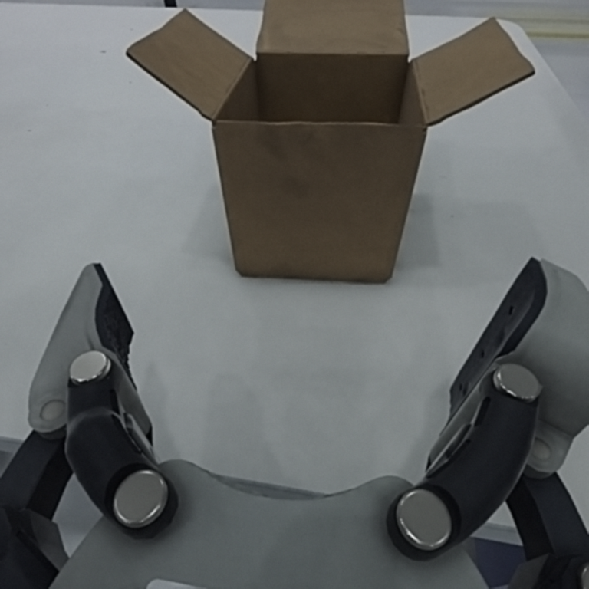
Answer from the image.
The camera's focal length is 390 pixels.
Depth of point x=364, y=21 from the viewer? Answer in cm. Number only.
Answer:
20.4
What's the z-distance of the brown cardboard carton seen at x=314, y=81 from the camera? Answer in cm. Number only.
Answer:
20.1
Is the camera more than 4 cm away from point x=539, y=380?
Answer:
Yes
